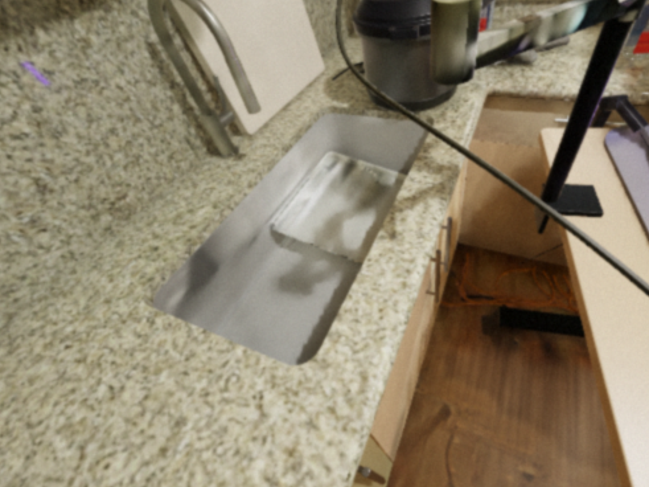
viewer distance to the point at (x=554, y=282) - 120.8 cm
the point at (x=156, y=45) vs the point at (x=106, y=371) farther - the point at (x=156, y=45)
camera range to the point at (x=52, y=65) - 58.1 cm
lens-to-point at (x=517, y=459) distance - 92.2 cm
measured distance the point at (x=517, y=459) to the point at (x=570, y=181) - 92.0 cm
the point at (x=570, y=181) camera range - 49.8 cm
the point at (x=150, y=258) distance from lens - 65.2 cm
